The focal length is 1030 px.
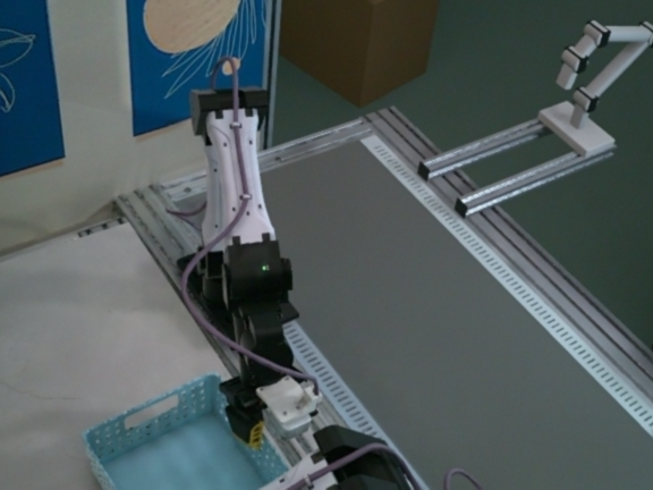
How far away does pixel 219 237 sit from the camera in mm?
1282

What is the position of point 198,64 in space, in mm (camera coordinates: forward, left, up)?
(1768, 218, 310)

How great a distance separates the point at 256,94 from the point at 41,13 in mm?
411

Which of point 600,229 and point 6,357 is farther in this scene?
point 600,229

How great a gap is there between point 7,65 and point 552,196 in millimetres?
2005

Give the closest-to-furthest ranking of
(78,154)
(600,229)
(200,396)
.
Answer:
(200,396), (78,154), (600,229)

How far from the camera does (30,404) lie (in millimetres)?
1528

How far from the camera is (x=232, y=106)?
55.02 inches

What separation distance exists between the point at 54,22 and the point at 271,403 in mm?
680

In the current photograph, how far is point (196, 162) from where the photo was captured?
1917 mm

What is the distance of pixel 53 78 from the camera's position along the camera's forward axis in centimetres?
162.3

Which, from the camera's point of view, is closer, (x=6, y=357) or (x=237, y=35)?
(x=6, y=357)

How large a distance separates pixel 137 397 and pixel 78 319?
18.5 centimetres

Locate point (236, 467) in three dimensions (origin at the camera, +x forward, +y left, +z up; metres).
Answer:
(1.477, 0.129, -0.320)

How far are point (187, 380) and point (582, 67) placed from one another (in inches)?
36.18

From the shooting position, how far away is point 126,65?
1684mm

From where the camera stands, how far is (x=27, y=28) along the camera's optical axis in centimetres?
154.1

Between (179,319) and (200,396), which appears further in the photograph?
(179,319)

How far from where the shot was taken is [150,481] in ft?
4.756

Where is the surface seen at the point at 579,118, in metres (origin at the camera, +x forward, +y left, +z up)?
(2.021, -0.502, 0.251)

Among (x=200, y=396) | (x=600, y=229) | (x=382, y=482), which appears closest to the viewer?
(x=382, y=482)

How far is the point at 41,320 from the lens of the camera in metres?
1.642

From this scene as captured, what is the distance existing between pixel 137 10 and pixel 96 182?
333 millimetres
